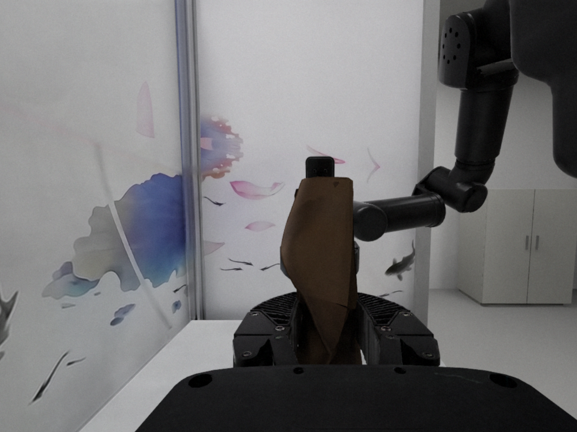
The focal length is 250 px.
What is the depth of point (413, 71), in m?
0.745
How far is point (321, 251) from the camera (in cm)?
14.4
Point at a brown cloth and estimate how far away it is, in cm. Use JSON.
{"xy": [317, 199], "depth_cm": 16.4}
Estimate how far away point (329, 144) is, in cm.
76.3
